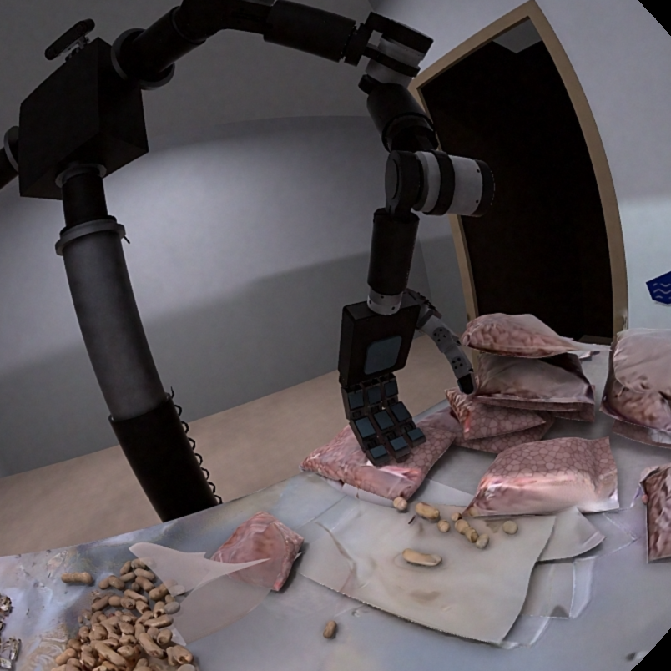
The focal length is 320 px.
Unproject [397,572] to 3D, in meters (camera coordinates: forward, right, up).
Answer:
(0.287, 0.074, -0.262)

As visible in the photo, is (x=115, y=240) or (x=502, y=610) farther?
(x=115, y=240)

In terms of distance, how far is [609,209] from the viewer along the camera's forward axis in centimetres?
80.6

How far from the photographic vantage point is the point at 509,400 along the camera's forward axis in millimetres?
448

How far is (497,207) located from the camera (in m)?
1.743

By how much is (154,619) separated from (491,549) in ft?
1.274

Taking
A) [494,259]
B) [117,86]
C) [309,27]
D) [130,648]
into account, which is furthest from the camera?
[494,259]

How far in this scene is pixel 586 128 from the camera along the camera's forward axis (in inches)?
29.35

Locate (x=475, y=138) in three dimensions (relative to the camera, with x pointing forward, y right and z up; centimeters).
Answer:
(162.9, 90.2, 122.3)

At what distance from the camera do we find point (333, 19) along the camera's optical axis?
30.4 centimetres

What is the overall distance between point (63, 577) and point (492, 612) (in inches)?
22.28

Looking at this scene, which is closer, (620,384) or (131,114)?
(620,384)

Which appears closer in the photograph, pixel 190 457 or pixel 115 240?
pixel 115 240

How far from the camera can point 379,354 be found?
1.435 ft

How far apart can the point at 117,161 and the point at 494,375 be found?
2.803 ft

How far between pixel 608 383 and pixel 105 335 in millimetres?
870

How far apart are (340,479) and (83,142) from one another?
2.499 ft

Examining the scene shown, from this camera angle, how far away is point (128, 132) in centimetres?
47.3

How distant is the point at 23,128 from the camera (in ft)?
1.225

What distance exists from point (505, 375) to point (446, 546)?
0.259 meters

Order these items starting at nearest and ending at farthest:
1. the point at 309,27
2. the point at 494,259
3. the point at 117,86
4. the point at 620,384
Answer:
the point at 309,27
the point at 620,384
the point at 117,86
the point at 494,259

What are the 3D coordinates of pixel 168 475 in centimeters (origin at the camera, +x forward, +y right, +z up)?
(57.1, -34.8, -29.9)

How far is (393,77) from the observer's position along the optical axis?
37.1cm
